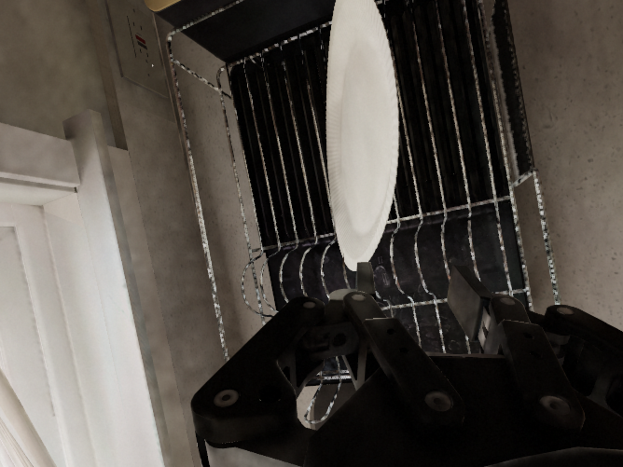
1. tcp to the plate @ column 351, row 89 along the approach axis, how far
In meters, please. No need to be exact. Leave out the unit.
0.18
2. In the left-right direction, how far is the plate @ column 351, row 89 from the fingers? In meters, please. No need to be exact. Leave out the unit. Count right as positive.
-0.03
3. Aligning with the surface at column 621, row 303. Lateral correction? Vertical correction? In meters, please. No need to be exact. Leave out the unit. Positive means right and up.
[+0.29, -0.11]
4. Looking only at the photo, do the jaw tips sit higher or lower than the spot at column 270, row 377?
higher
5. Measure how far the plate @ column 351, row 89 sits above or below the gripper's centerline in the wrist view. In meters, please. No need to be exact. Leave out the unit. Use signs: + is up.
+0.11
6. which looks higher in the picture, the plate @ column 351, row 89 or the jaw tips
the plate @ column 351, row 89
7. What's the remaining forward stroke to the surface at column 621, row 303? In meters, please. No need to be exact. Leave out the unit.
0.18
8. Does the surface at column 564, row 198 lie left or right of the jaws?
right
